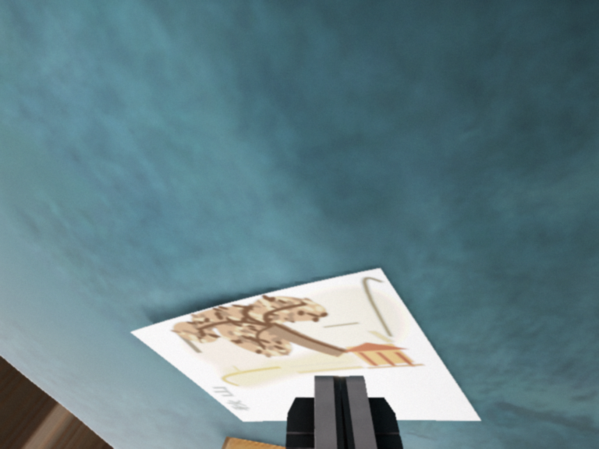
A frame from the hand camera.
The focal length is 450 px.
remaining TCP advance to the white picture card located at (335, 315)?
Approx. 5.7 cm
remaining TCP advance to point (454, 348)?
Approx. 4.5 cm
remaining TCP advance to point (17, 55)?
Approx. 8.2 cm
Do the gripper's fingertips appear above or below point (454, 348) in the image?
Below
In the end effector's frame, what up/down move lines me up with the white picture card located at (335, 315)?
Down by 1.5 cm
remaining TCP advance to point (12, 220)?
Approx. 11.5 cm
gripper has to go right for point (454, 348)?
Yes
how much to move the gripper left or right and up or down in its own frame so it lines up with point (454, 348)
Right by 4.8 cm, down by 2.1 cm
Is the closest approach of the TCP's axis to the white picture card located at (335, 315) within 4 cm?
Yes
